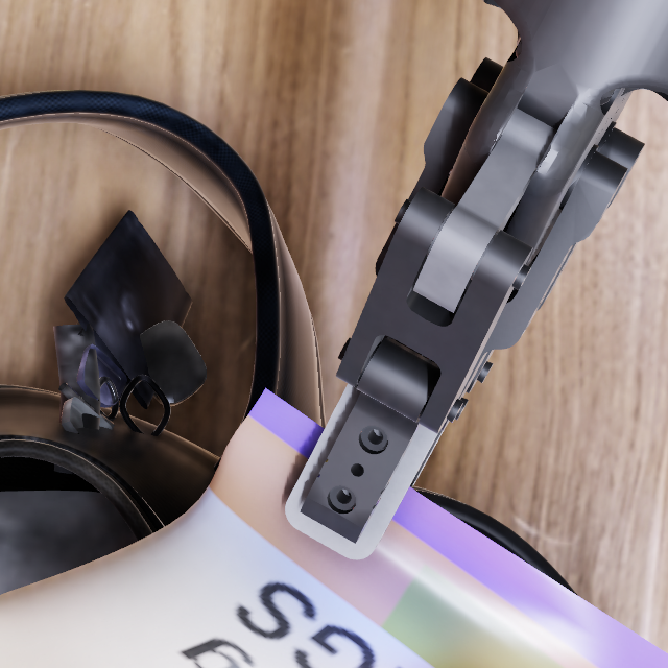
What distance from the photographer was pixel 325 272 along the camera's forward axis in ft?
2.590

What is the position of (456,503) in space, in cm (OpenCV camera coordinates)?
(3.4, 4.7, 68.0)

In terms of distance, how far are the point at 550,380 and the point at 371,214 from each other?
3.12 inches

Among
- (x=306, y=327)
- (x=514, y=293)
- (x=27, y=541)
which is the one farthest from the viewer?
(x=306, y=327)

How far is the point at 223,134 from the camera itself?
0.798 metres

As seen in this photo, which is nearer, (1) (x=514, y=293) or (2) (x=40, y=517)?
(1) (x=514, y=293)

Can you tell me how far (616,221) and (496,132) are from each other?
1.071ft

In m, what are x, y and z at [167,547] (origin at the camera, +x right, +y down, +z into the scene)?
(-0.037, 0.048, 0.547)

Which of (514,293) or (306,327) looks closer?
(514,293)

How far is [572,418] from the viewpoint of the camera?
2.561 feet

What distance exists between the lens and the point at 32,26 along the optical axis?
805mm

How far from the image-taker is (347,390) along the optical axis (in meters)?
0.526

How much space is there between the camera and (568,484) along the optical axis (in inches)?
30.57

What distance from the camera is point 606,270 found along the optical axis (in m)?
0.789

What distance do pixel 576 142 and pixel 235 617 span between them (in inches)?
5.34

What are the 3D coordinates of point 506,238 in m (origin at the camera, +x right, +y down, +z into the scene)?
(0.033, -0.018, 0.459)

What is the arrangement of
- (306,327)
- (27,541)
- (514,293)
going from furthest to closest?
(306,327) → (27,541) → (514,293)

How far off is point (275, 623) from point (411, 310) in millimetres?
95

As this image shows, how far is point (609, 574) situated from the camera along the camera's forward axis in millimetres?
771

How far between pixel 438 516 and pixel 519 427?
9.57 inches

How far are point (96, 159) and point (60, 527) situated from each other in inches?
5.75

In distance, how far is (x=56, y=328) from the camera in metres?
0.720

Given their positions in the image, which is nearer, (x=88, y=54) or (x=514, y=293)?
(x=514, y=293)
